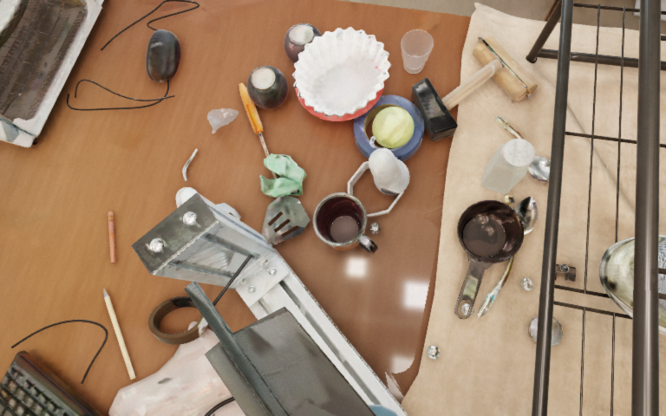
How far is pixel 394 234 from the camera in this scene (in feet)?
2.04

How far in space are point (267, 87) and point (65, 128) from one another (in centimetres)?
40.1

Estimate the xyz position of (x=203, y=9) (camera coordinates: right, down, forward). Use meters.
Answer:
(-0.251, -0.384, 0.774)

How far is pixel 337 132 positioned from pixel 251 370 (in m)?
0.44

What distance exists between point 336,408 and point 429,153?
44.2cm

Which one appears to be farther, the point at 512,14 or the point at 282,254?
the point at 512,14

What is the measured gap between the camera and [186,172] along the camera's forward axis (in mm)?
688

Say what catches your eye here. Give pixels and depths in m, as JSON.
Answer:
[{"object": "dark mug", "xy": [332, 225], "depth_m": 0.631}, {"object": "black metal shoe rack", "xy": [647, 123], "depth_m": 0.302}, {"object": "paper coffee filter", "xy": [328, 68], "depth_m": 0.684}, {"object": "translucent container", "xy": [507, 166], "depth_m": 0.534}, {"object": "candle holder", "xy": [300, 36], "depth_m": 0.670}]

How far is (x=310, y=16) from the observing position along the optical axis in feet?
2.44

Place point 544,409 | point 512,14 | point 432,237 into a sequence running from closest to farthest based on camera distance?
point 544,409 < point 432,237 < point 512,14

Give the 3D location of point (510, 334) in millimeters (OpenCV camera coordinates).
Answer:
(251, 180, 565)

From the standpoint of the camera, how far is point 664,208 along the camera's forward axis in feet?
1.92

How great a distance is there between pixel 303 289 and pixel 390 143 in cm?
25.8

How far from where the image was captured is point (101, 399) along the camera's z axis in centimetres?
60.7

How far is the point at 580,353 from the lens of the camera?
1.804 feet

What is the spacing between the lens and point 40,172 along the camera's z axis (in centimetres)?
72.0

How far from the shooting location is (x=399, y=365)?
574 mm
